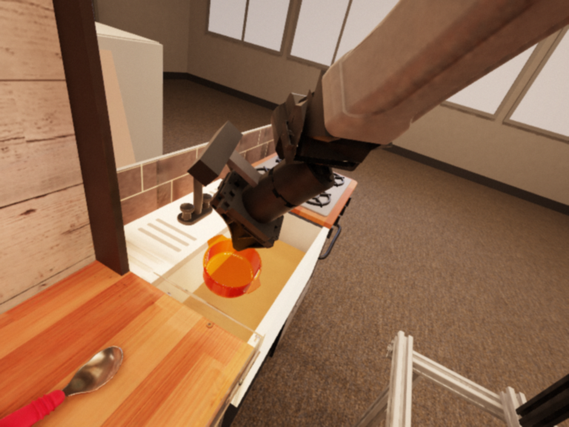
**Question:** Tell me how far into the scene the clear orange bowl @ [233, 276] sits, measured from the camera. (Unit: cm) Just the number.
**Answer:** 42.2

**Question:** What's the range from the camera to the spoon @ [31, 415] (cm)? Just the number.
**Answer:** 21.3

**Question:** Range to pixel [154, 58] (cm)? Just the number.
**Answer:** 104.1

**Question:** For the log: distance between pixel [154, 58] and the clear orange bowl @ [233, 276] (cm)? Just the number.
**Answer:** 101.7

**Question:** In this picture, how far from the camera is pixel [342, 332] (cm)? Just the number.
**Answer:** 100.5

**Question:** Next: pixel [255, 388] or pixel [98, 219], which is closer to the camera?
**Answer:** pixel [98, 219]

